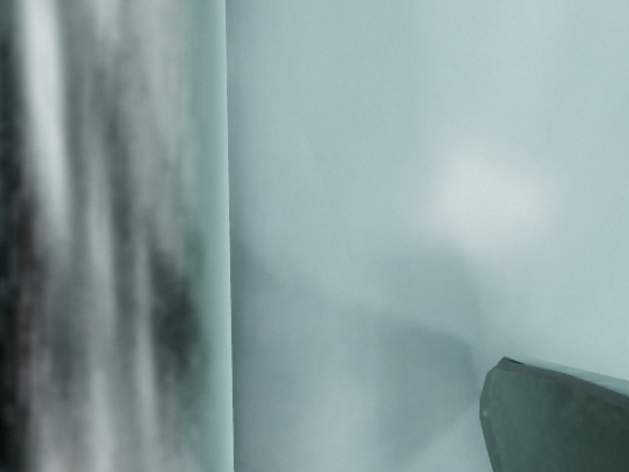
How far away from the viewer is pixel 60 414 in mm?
62

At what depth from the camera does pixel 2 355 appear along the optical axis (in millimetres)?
59

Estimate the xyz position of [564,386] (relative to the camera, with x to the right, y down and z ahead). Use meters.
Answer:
(0.026, 0.016, 0.070)

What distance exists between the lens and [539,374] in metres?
0.078

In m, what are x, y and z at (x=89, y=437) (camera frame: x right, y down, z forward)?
(-0.022, 0.020, 0.063)

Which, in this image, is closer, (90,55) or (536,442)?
(90,55)

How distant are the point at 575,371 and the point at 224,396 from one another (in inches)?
1.64

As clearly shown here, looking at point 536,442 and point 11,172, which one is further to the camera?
point 536,442

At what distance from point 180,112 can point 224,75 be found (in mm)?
10

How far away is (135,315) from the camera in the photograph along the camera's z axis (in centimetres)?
6.1

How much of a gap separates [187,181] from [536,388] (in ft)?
0.156

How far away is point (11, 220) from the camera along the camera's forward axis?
5.5cm

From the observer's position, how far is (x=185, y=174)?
0.060 metres

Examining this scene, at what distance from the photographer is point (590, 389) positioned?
2.61 inches

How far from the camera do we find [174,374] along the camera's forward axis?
6.6cm

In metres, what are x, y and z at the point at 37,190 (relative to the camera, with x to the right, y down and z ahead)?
(-0.024, -0.004, 0.054)

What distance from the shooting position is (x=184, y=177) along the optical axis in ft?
0.197

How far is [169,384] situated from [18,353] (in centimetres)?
1.5
